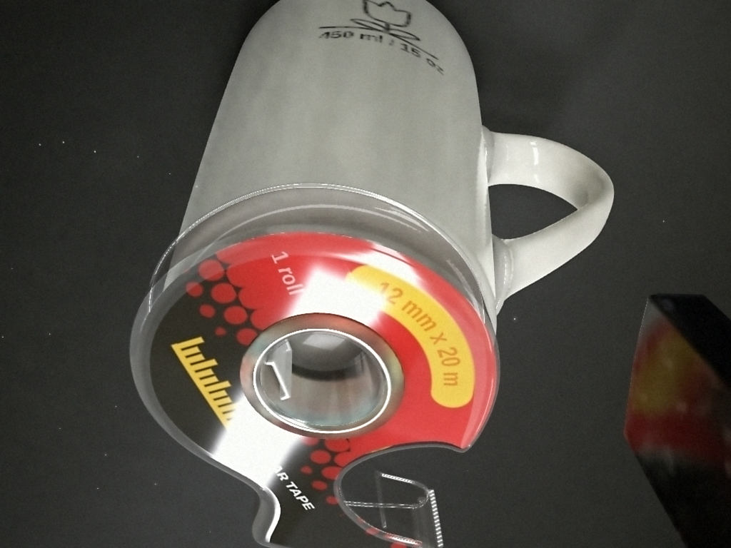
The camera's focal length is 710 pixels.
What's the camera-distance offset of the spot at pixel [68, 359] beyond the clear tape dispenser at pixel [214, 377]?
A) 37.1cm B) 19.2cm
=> B) 19.2cm
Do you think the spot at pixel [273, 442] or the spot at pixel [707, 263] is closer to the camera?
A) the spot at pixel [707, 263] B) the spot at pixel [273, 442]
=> B) the spot at pixel [273, 442]
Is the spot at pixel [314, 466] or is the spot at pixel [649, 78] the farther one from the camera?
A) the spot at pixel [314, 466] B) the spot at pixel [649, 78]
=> B) the spot at pixel [649, 78]
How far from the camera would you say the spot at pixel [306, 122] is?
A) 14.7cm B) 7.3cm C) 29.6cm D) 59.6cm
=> A) 14.7cm
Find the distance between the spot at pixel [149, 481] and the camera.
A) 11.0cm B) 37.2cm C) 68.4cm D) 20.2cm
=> B) 37.2cm
